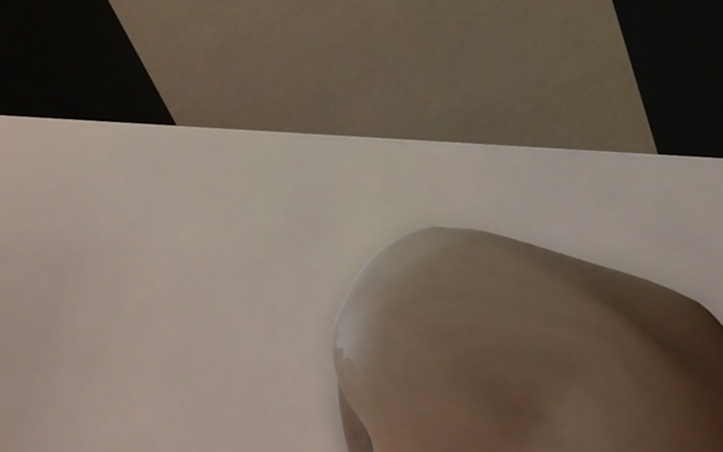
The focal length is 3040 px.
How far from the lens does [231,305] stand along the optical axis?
0.994 meters

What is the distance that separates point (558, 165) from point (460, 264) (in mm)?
92

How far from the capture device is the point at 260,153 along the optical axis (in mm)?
1021

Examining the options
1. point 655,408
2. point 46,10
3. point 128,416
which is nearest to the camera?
point 655,408

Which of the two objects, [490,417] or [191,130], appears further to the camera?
[191,130]

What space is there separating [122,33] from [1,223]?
745mm

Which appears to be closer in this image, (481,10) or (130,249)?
(130,249)

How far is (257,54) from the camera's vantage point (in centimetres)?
198.8

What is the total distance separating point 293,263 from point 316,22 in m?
1.004

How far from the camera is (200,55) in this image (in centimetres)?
199.9

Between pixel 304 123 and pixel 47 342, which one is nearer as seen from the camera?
pixel 47 342

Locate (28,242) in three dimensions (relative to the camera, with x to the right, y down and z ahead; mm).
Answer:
(-112, 6, 1025)

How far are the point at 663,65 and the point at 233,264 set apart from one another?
0.460 m

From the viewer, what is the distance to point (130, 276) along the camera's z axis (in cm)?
100.9

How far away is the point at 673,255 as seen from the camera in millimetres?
964

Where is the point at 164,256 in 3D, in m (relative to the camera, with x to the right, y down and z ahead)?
(-0.066, 0.010, 1.010)

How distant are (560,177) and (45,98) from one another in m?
0.722

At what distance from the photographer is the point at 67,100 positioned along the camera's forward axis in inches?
66.84

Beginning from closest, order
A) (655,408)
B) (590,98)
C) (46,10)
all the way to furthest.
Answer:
(655,408), (46,10), (590,98)

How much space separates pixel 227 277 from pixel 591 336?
0.526ft

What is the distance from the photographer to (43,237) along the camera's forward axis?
1.025 meters

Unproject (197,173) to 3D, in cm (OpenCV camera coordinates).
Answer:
(-5.5, -1.8, 102.3)

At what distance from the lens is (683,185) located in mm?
976
